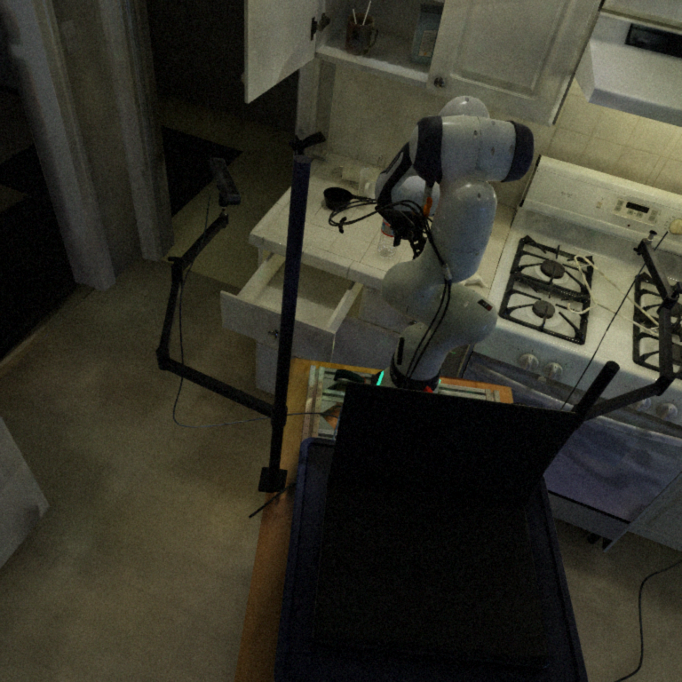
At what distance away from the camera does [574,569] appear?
219.5 centimetres

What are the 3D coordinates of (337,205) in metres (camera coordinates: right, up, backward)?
(-0.011, 0.466, -1.992)

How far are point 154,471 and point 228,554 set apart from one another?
1.493 feet

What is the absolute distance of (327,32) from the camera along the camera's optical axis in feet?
5.878

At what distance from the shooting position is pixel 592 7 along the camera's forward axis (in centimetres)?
140.7

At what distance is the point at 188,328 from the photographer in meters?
2.801

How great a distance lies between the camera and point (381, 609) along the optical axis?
93.3cm

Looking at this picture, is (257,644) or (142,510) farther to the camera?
(142,510)

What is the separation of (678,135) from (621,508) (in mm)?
1236

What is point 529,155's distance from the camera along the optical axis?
3.264 feet

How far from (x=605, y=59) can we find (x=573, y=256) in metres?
0.735

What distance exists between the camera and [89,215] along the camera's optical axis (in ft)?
8.498

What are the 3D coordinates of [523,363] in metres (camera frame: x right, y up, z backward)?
(0.546, -0.068, -1.733)

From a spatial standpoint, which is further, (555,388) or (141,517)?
(141,517)

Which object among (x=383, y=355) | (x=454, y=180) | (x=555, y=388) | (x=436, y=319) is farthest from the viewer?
(x=383, y=355)

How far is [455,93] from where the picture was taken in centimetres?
166.0

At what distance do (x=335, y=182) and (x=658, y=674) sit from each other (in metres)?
2.054
